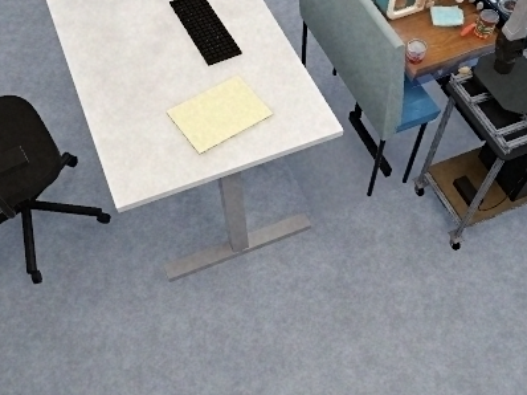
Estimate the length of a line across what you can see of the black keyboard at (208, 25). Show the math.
True span ~ 12.9 cm
Opposite edges: (190, 37), (219, 19)
Apparent span = sqrt((219 - 190)**2 + (37 - 19)**2) = 34 px
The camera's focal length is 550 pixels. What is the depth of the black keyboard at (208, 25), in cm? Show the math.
Depth = focal length * true span / apparent span = 550 * 12.9 / 34 = 208.7 cm
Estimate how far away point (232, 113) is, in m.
1.783
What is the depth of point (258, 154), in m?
1.713
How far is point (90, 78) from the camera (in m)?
1.859
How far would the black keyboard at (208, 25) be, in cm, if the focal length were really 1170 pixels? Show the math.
Depth = focal length * true span / apparent span = 1170 * 12.9 / 34 = 443.9 cm
